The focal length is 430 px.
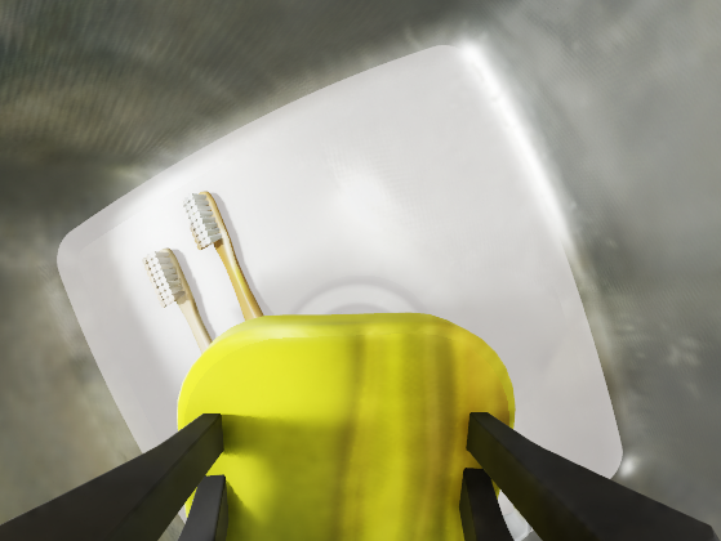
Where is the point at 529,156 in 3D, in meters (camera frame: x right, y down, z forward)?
(0.093, -0.064, 0.219)

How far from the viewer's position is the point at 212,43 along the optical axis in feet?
0.506

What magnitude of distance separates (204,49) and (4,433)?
18.9 centimetres

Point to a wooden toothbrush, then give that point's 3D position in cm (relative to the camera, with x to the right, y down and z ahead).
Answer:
(158, 269), at (-10.0, -0.2, 19.4)

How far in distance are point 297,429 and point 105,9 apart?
0.481 feet

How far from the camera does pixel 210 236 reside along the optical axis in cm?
19.7

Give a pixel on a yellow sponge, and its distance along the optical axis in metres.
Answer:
(325,461), 0.097 metres

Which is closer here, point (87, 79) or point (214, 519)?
point (214, 519)

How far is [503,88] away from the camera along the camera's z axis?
215 millimetres

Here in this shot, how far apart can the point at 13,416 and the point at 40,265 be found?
0.307ft

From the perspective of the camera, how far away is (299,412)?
9.6cm

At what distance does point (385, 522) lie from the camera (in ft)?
0.322

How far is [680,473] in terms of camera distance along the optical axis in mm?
180

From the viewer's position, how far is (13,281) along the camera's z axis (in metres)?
0.175

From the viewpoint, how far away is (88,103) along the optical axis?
0.143m

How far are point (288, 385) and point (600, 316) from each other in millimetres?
197

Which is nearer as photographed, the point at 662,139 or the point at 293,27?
the point at 662,139

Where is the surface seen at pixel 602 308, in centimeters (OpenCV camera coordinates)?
(13.8, 1.9, 21.5)

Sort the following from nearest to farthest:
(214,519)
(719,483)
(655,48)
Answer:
(214,519) < (655,48) < (719,483)
